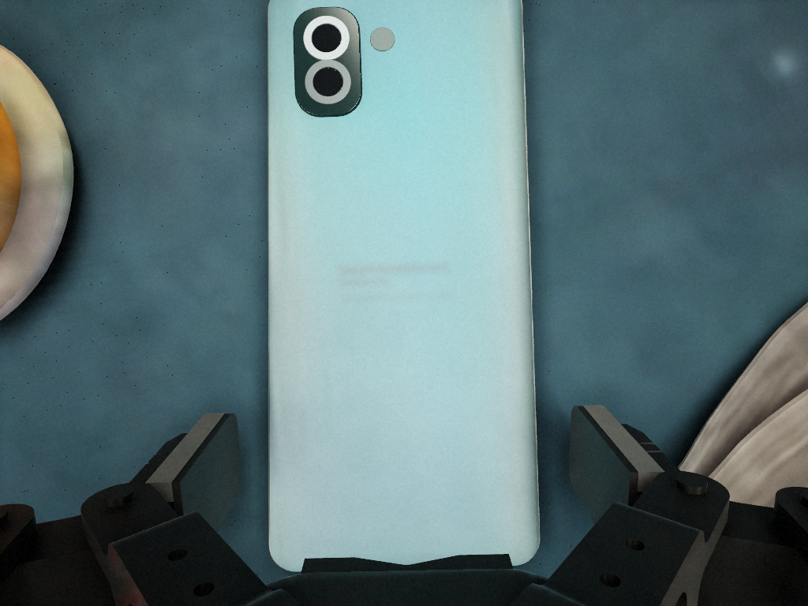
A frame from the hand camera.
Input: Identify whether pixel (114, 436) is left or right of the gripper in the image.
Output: left
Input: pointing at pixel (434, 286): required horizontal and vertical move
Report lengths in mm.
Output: right by 8, then up by 38
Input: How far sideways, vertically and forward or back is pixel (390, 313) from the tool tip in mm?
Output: left by 4, then up by 31, then forward by 7
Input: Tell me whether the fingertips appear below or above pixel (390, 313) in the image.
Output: below
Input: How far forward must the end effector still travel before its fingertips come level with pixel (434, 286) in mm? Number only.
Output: 9
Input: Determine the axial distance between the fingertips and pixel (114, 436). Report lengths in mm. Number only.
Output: 7
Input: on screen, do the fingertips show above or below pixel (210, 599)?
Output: above
